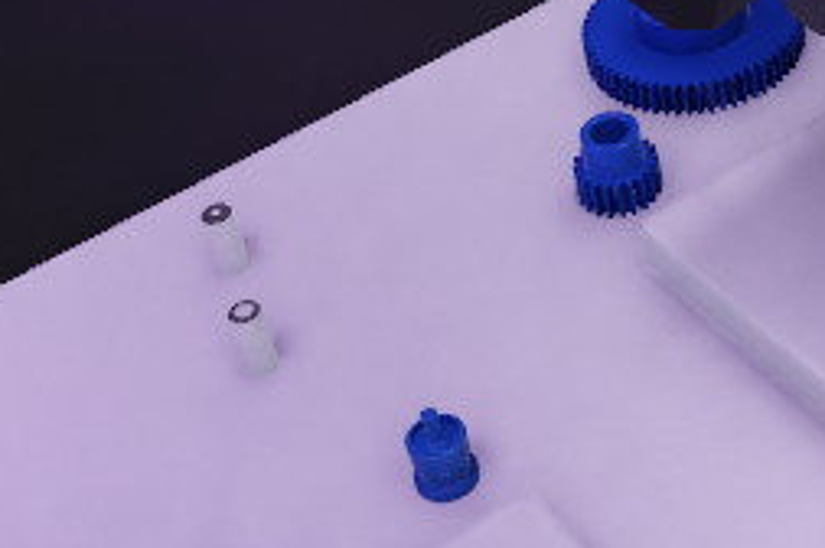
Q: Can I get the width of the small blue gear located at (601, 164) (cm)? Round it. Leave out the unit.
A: 2
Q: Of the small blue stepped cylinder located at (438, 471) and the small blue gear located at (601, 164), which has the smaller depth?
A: small blue stepped cylinder
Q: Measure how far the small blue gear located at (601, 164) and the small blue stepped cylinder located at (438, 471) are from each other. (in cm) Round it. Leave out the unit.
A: 10
